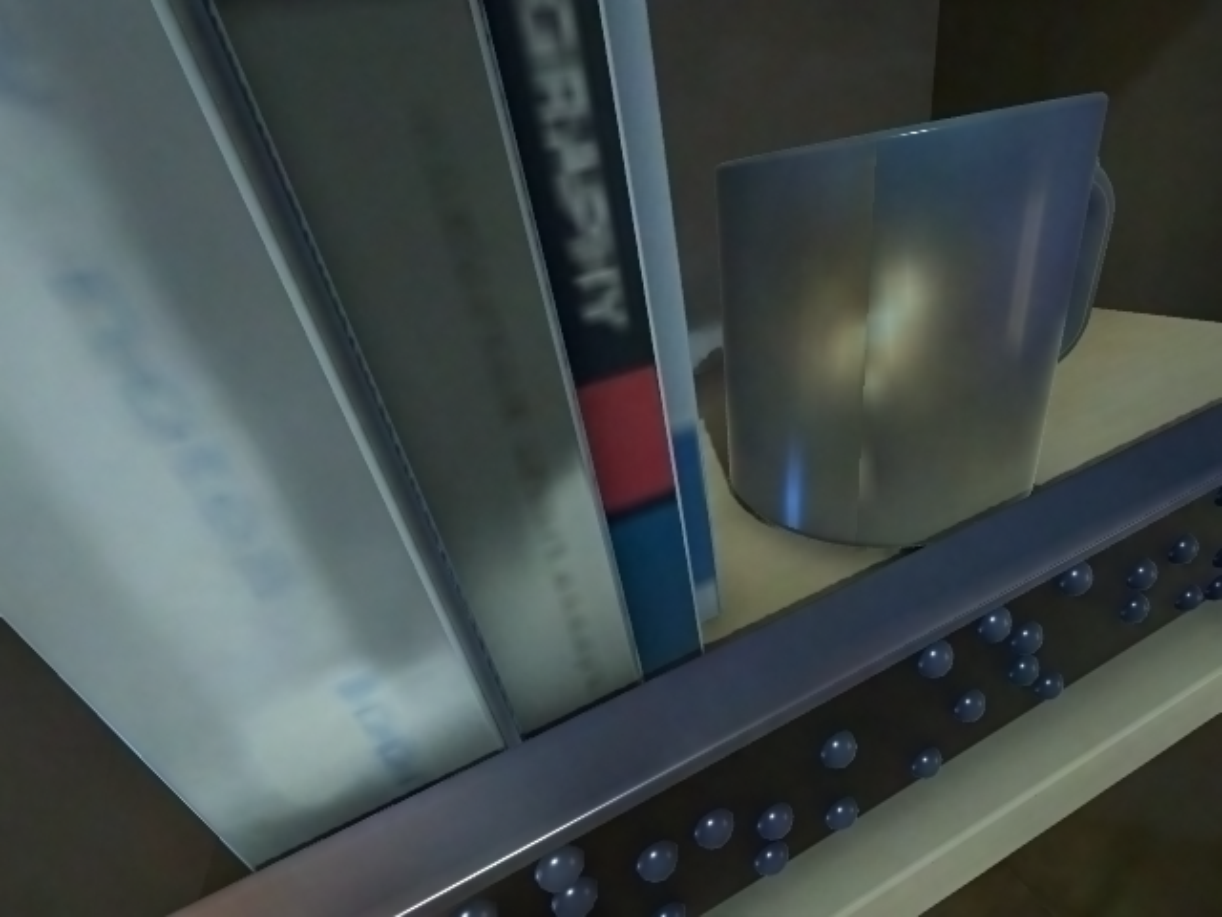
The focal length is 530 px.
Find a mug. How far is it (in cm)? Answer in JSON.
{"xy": [955, 318], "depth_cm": 11.2}
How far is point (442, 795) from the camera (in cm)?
6.2
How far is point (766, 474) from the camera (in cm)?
14.8
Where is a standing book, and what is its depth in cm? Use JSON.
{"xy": [396, 266], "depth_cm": 5.6}
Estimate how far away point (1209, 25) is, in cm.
19.5
